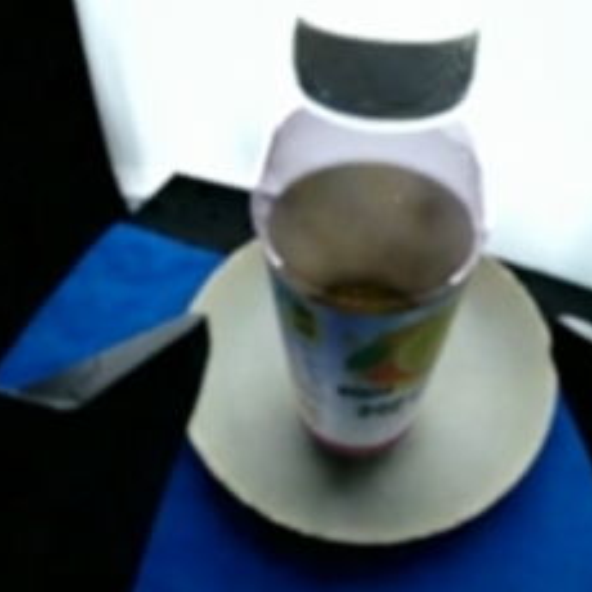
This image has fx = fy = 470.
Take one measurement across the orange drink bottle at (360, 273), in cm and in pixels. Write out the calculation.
Physical size ≈ 5.5 cm
Edges: (267, 266), (467, 281)
Size in the image = √((467 - 267)² + (281 - 266)²) = 201 px
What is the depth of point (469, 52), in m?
0.083
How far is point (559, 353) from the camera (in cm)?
10.7
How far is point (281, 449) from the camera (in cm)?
22.5
